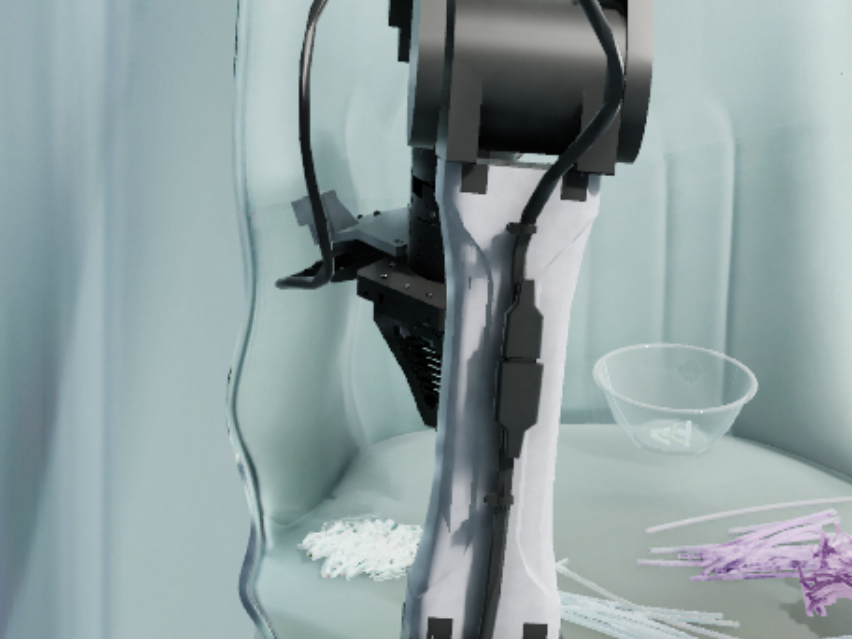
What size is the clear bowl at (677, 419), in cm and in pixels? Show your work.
Physical span ≈ 9.2 cm
Edge pixels: (607, 399), (749, 399)
Span in the image = 749 - 607 = 142 px
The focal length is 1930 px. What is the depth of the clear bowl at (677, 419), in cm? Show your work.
Depth = focal length * physical span / span in the image = 1930 * 9.2 / 142 = 125.0 cm
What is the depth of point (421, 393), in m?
1.11
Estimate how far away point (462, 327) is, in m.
0.77
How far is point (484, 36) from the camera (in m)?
0.73
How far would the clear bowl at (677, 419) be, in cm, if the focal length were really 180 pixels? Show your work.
Depth = focal length * physical span / span in the image = 180 * 9.2 / 142 = 11.7 cm
